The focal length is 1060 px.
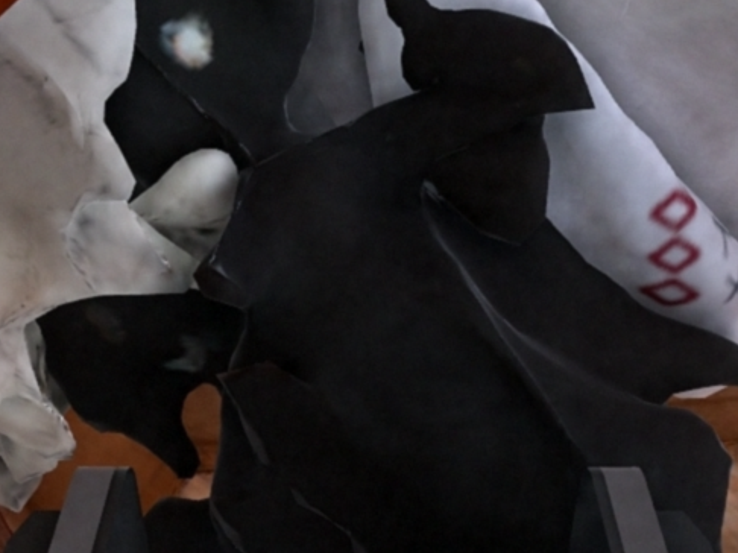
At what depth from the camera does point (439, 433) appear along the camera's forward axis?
0.160 m

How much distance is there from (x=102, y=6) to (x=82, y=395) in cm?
10.0

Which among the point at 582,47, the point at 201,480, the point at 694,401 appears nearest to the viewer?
the point at 582,47

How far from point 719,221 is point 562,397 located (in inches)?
2.36

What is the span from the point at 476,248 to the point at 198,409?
0.461ft

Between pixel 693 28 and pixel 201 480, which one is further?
pixel 201 480

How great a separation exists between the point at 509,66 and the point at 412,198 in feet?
0.092

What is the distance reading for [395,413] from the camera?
0.527 feet

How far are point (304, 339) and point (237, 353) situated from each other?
0.013m

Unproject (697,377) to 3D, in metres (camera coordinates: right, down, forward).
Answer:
(0.056, 0.017, 0.181)

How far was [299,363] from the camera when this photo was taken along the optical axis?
0.159 m

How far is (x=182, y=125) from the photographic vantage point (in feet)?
0.575

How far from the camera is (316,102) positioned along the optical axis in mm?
204

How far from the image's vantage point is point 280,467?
0.543 feet

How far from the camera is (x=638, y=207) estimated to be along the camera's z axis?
0.180 metres

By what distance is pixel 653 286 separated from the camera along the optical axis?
0.619 feet

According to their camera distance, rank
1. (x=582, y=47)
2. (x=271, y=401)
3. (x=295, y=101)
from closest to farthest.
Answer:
(x=271, y=401), (x=582, y=47), (x=295, y=101)

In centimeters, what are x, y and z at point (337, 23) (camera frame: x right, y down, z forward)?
(-0.6, -4.6, 19.2)

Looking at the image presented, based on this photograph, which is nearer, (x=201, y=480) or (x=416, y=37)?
(x=416, y=37)

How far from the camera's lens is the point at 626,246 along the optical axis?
7.26 inches

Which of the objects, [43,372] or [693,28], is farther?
[43,372]

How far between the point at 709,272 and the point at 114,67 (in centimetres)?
10.7

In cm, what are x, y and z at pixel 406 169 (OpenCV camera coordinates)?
(0.6, -1.8, 17.9)
